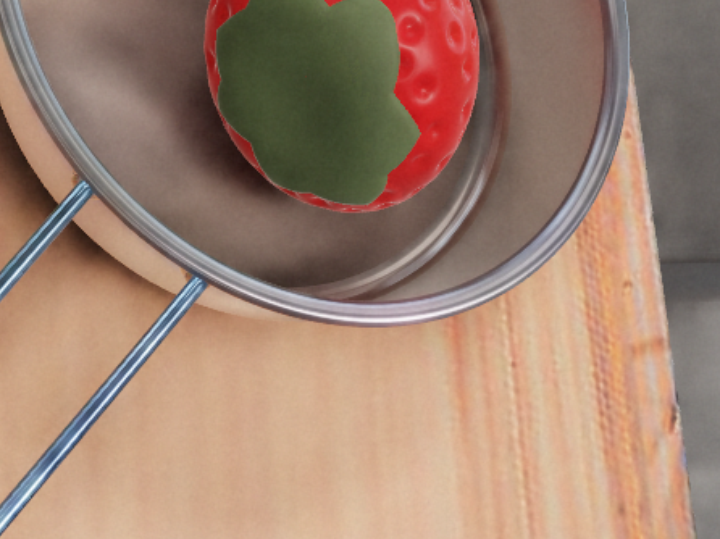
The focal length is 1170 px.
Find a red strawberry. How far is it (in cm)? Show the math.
Pixel: (385, 20)
Endpoints: (208, 80), (479, 41)
Apparent span = sqrt((479 - 208)**2 + (80 - 41)**2) = 274 px
Real span ~ 3.7 cm
Depth = focal length * real span / apparent span = 1170 * 3.7 / 274 = 15.8 cm
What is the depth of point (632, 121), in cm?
21.8
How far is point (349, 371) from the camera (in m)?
0.179
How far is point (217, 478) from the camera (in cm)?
16.5
